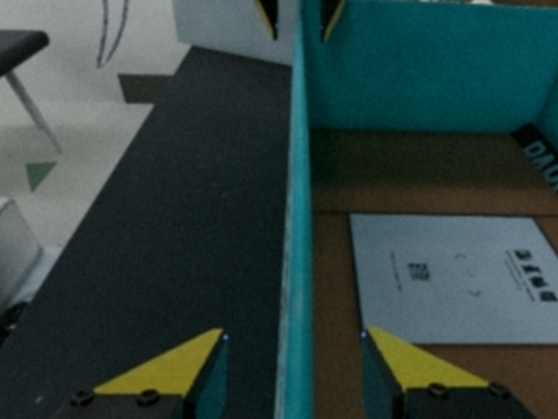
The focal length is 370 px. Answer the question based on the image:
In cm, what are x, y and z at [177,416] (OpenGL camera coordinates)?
(-1.6, -3.3, -7.2)

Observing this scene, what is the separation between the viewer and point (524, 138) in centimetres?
39.2

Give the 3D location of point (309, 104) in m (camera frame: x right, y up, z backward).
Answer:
(0.036, 0.121, -0.398)

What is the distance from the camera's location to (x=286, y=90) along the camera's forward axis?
0.495 meters

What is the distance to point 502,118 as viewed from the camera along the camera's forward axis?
39.6 cm

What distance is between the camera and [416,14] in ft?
1.045

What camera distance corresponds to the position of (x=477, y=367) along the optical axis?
236 millimetres

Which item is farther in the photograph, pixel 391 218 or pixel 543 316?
pixel 391 218

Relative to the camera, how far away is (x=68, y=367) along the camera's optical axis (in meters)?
0.251

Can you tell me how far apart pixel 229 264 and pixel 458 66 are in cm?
30.1

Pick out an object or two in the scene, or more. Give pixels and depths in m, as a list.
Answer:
- white paper card [397, 275]: 0.279 m

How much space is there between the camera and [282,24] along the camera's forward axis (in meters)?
0.509

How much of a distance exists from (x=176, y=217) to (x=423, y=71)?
28.6 cm

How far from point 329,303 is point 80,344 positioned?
159 millimetres

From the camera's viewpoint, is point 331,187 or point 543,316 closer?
point 543,316

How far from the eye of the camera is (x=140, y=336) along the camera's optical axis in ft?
0.860

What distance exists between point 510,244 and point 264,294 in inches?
7.96

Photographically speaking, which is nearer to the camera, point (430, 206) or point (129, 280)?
point (129, 280)
